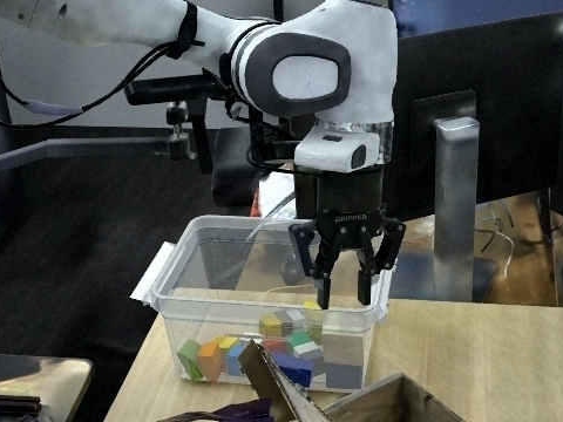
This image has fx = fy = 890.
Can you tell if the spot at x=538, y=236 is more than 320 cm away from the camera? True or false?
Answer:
False.
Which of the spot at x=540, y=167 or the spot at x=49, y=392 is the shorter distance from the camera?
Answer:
The spot at x=49, y=392.
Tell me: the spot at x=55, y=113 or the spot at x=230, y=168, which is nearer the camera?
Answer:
The spot at x=55, y=113.
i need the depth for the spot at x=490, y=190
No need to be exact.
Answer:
165 cm.
